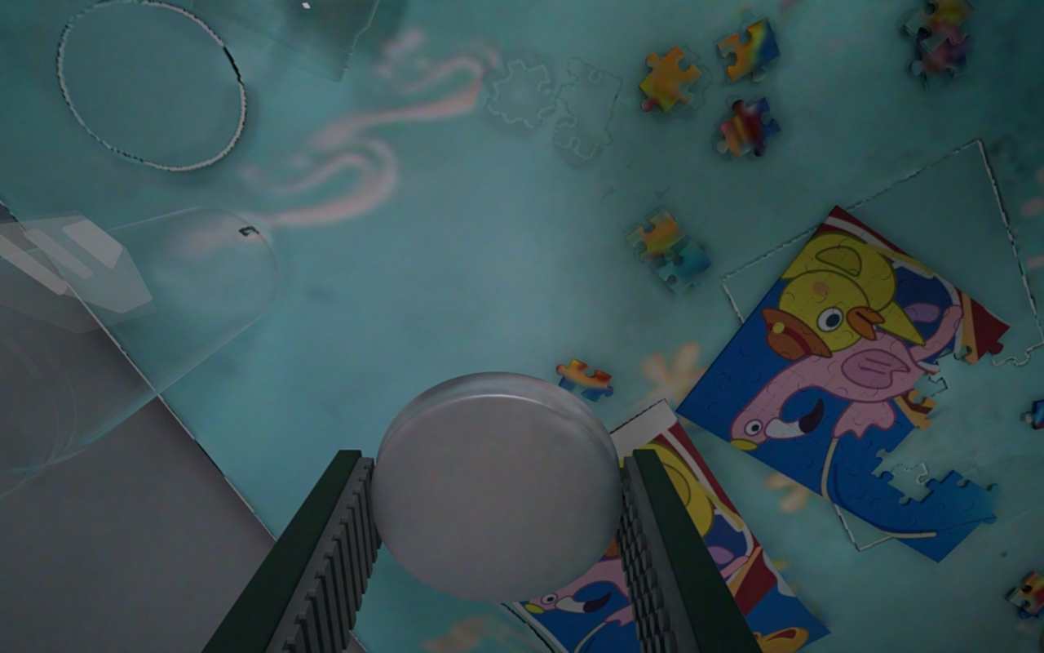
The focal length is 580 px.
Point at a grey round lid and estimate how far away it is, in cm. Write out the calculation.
Position in the image: (465, 500)
Opposite edges: (370, 487), (621, 487)
Size in pixels = 621 − 370 = 251 px
Actual size ≈ 5.1 cm
Depth = focal length × actual size / size in pixels = 580 × 5.1 / 251 = 11.8 cm
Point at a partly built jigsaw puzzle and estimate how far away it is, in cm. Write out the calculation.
Position in the image: (870, 397)
Opposite edges: (816, 493), (957, 289)
Size in pixels = √((957 − 816)² + (493 − 289)²) = 248 px
Actual size ≈ 10.2 cm
Depth = focal length × actual size / size in pixels = 580 × 10.2 / 248 = 23.9 cm
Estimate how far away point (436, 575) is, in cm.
12.4
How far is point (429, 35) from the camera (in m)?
0.20
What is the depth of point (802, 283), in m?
0.22
